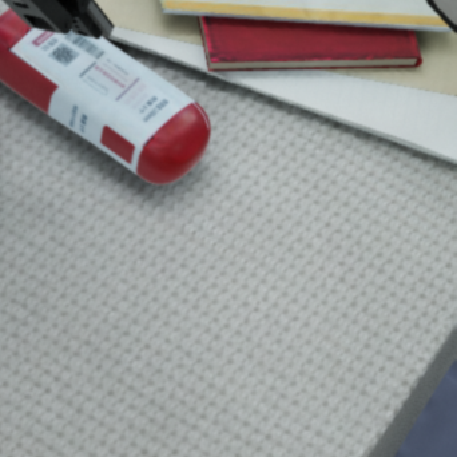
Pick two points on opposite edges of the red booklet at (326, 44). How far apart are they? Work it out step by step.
Real size ≈ 14.7 cm
Edge pixels: (203, 44), (418, 44)
Size in the image = 418 − 203 = 215 px
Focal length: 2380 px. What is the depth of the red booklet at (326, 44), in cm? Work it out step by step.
Distance from the camera = focal length × real size / size in the image = 2380 × 14.7 / 215 = 162.7 cm
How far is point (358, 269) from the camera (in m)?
1.498
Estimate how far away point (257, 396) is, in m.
1.431
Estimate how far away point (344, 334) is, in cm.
146.6
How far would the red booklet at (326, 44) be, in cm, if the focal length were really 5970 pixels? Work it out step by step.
Distance from the camera = focal length × real size / size in the image = 5970 × 14.7 / 215 = 408.2 cm
